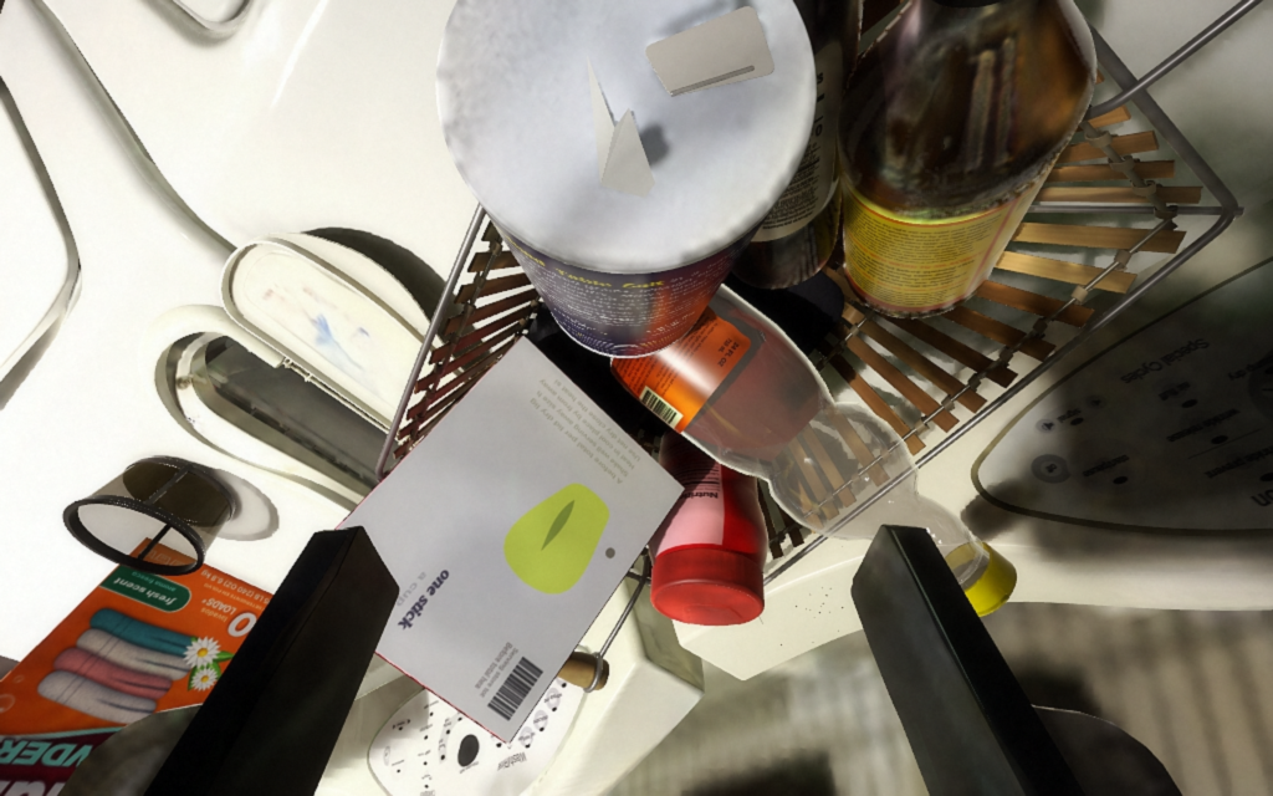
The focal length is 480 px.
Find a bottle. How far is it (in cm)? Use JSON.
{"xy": [980, 129], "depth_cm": 13.4}
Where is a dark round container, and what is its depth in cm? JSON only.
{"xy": [149, 509], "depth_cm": 34.3}
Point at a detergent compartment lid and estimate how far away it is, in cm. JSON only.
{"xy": [338, 331], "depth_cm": 30.5}
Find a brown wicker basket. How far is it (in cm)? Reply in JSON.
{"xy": [1026, 345], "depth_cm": 23.2}
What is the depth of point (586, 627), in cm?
23.6
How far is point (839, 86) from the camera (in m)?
0.159
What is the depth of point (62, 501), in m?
0.409
